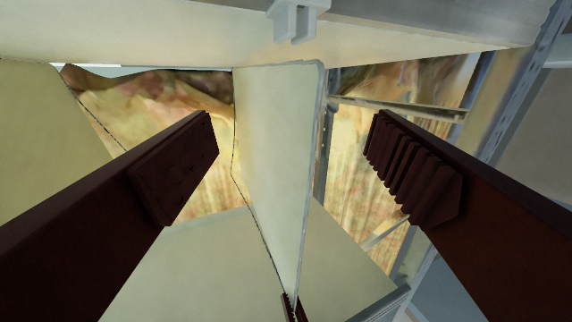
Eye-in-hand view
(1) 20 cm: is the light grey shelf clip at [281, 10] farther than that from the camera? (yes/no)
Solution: no
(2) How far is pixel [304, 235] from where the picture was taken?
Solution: 15.5 cm
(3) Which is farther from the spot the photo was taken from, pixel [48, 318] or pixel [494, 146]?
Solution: pixel [494, 146]
